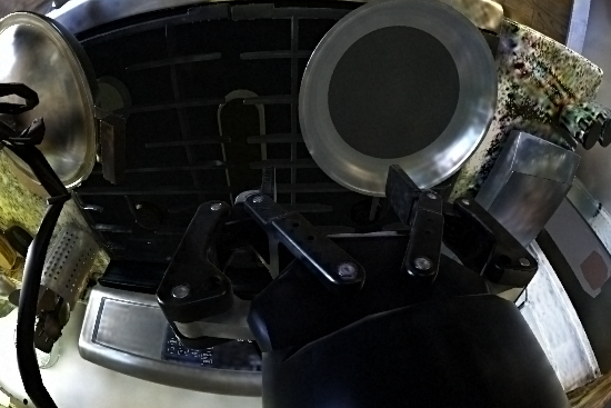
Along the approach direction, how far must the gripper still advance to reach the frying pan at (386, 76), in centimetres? approximately 17.1 cm
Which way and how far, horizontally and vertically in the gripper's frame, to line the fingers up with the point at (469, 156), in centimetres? right: 23.2 cm, then down: 4.4 cm
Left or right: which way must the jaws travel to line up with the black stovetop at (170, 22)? left
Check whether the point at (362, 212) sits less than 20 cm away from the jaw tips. no
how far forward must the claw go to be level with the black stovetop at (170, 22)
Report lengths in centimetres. approximately 17.2 cm
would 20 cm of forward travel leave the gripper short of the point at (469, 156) no
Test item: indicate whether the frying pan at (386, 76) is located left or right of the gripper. right
